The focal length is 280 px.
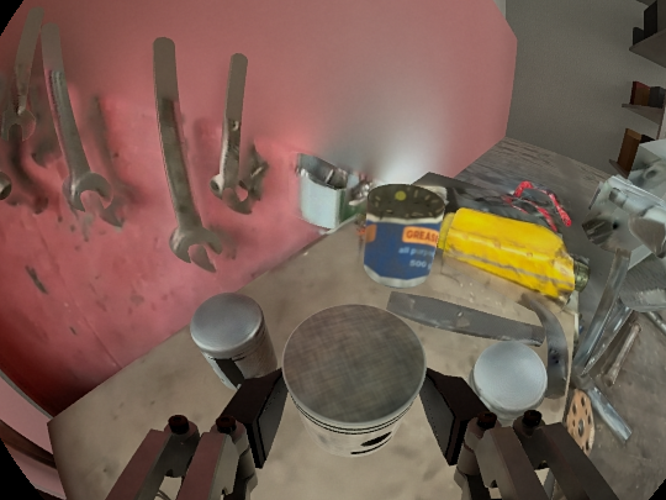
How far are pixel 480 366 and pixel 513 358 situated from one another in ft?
0.085

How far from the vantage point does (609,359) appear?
11.05 inches

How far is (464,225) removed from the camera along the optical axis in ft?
1.143

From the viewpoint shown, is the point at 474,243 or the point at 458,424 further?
the point at 474,243

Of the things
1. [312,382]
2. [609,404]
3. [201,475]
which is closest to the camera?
[201,475]

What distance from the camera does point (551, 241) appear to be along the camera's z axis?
30.2 centimetres

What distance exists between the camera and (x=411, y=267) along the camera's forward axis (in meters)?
0.289

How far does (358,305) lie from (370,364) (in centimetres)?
3.2

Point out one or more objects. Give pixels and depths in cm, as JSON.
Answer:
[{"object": "blue grease can", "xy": [400, 258], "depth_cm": 28.3}, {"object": "yellow oil bottle", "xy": [481, 254], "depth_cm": 30.6}, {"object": "cylinder", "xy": [366, 363], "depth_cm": 9.4}]

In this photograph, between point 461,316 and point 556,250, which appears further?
point 556,250

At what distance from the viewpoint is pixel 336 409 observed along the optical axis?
82mm

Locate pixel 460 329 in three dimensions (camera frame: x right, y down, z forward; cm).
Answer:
(12.1, 7.7, 23.7)

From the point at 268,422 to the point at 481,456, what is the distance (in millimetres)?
64

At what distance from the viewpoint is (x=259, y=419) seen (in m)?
0.069

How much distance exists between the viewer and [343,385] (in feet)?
0.288

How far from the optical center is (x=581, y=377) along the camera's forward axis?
261 mm

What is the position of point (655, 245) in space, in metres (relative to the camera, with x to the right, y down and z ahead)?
(0.345, 0.001, 0.147)

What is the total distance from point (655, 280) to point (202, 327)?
19.69 inches
